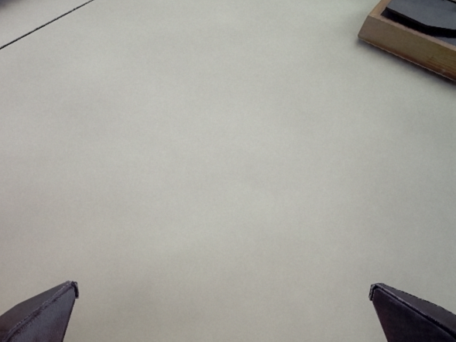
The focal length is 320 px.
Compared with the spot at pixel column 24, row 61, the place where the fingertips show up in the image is lower.
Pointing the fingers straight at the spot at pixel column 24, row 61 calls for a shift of 15.3 centimetres left and 5.3 centimetres up.
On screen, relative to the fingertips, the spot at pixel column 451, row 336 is lower.
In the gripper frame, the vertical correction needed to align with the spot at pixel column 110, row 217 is 2.7 centimetres down.
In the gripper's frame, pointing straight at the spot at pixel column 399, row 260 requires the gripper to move down.
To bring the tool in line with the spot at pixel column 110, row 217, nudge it left.
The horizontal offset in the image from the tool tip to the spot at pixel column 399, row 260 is 10.5 centimetres right.
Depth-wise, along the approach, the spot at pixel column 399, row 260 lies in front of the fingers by 8.2 centimetres.
